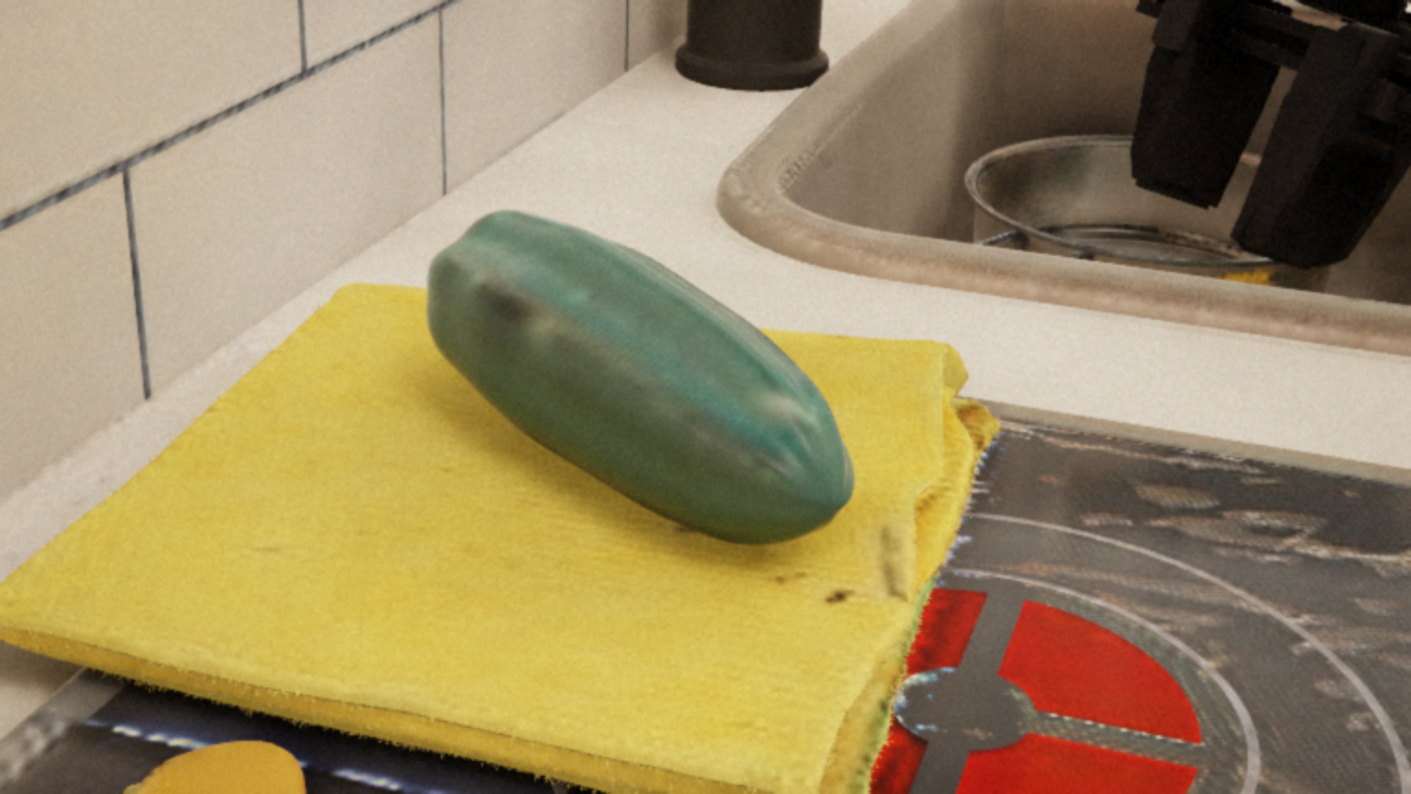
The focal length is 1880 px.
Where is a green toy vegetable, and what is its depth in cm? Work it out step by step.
Pixel: (643, 372)
Endpoints: (582, 468), (699, 289)
Apparent size = sqrt((699 - 582)^2 + (468 - 289)^2) = 214 px
Real size ≈ 2.6 cm
Depth = focal length * real size / apparent size = 1880 * 2.6 / 214 = 22.8 cm
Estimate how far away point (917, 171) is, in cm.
49.2
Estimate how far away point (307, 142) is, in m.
0.307
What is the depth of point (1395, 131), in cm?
38.4
